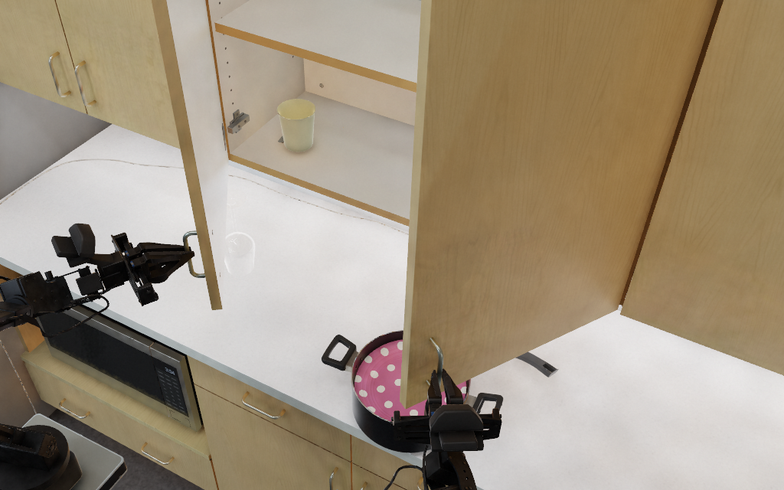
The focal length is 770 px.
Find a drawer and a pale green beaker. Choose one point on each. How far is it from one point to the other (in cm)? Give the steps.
Drawer: pixel (70, 405), depth ≈ 240.4 cm
Pale green beaker: pixel (298, 116), depth ≈ 170.8 cm
Difference in the image plane ≈ 111.8 cm
Depth difference = 240.4 − 170.8 = 69.6 cm
Straight-line distance = √(difference in the image plane² + depth difference²) = √(111.8² + 69.6²) = 131.7 cm
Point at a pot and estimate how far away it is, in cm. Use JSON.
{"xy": [367, 423], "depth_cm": 152.3}
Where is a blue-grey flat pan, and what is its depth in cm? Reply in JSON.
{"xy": [541, 365], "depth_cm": 162.3}
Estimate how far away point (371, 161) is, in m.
1.680
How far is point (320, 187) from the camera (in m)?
1.610
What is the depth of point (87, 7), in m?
1.592
